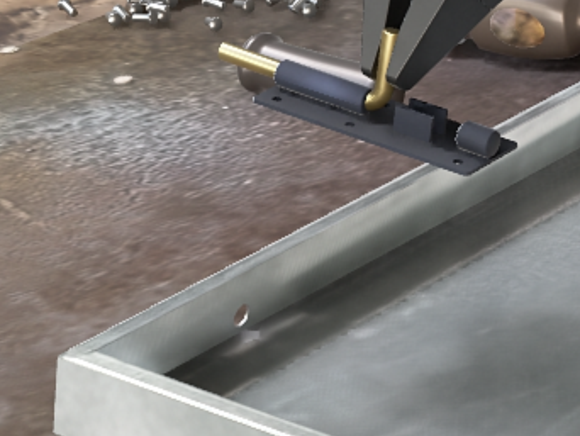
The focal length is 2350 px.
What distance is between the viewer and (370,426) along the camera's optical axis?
0.677 meters

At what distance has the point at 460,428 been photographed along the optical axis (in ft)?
2.203

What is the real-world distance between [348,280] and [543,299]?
2.62 inches

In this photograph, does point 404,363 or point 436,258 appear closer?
point 404,363

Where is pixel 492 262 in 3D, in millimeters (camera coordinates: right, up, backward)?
(67, -15, -773)

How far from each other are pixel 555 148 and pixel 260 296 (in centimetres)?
15.6

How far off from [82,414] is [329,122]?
4.32 inches

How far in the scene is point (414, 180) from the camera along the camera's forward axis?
2.531 ft

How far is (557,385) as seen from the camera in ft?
2.263

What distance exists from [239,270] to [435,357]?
6.5cm

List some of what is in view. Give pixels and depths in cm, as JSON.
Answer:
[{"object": "metal hardware", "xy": [397, 128], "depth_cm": 67.8}]

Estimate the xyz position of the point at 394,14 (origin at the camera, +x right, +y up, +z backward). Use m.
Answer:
(0.030, 0.059, -0.679)

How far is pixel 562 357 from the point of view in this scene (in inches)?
27.81

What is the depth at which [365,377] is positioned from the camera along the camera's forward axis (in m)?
0.705

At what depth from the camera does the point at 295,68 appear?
0.696 meters

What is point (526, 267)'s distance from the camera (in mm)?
767
